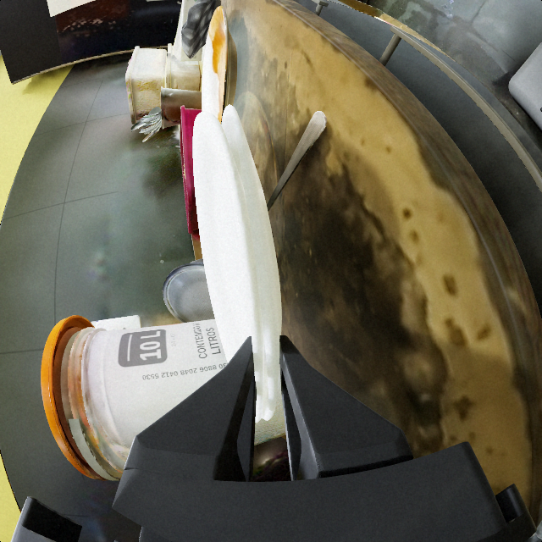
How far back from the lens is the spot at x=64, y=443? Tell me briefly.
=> Around 18.1cm.
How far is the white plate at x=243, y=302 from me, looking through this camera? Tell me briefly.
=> 16.9cm or so.
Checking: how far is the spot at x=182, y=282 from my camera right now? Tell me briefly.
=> About 40.9cm from the camera.
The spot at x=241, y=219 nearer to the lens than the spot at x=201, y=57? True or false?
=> true
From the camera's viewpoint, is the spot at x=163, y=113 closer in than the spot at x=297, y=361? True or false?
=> false
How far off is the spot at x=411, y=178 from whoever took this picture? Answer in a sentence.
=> That's 9.9cm.
